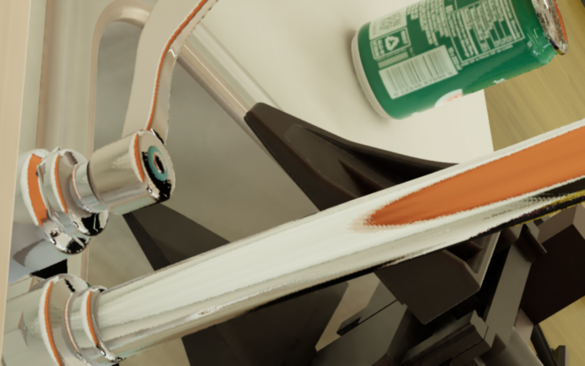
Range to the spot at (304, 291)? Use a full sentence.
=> The estimated depth of the spot at (304, 291) from the camera is 34.0 cm.
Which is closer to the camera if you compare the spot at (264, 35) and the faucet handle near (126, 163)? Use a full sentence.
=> Looking at the spot at (264, 35) and the faucet handle near (126, 163), the camera sits closer to the faucet handle near (126, 163).
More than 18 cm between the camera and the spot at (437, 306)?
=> Yes
